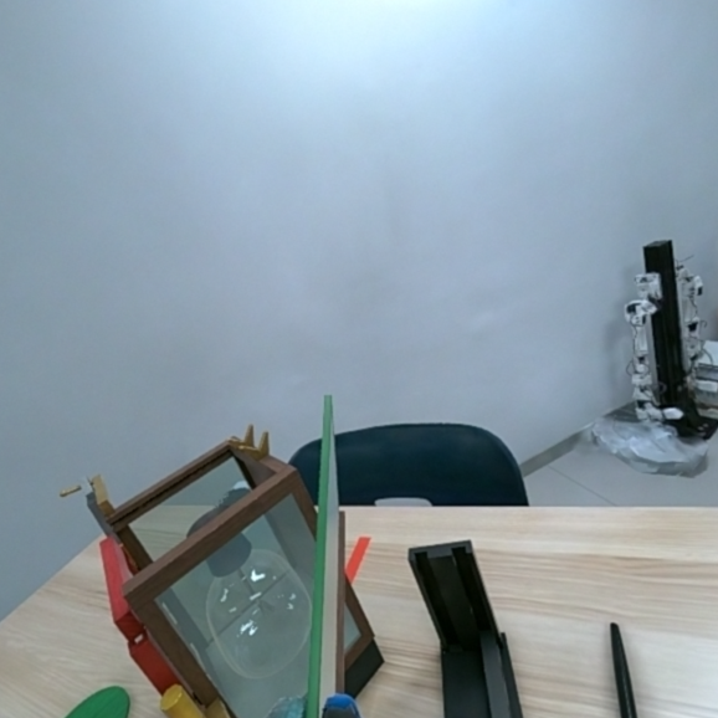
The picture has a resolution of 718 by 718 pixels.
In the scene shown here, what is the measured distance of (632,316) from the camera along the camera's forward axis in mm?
1404

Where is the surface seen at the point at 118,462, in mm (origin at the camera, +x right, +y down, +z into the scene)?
(-704, 304, 1085)

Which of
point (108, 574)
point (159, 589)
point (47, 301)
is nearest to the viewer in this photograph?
point (159, 589)

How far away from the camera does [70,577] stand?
0.72m

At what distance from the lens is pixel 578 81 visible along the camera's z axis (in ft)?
4.30

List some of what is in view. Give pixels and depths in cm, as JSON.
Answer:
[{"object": "rack", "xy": [485, 671], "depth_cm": 33.3}, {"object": "black rod", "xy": [620, 656], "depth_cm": 32.1}, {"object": "pane", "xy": [319, 637], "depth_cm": 10.2}]

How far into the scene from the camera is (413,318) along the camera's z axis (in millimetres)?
1288

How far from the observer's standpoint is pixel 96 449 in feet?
3.48

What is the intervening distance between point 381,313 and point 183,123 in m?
0.75

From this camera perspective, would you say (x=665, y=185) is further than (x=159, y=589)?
Yes

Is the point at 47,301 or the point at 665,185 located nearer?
the point at 47,301

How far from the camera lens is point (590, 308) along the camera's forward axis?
1517mm

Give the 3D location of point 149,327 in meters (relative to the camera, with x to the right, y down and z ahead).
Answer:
(-0.584, -0.087, 1.045)

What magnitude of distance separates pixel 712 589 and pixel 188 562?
0.47 meters

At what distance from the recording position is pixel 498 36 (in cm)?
119.7

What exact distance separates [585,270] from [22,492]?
1.98 m

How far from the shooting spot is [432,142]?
3.921ft

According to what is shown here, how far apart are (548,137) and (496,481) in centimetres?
126.8
